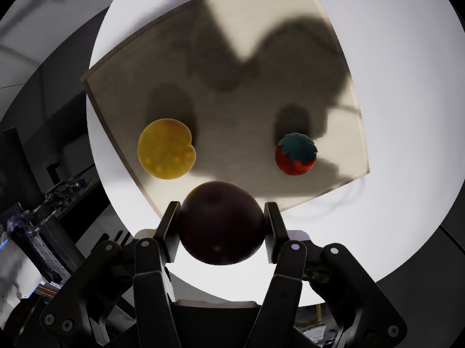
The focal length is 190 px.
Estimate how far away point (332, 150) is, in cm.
21.0
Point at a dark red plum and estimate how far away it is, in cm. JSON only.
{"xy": [237, 229], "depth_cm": 9.0}
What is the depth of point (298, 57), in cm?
16.8
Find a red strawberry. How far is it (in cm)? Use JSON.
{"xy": [295, 158], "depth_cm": 17.1}
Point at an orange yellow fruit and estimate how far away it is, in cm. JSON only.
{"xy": [174, 154], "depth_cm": 16.6}
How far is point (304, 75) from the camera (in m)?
0.176
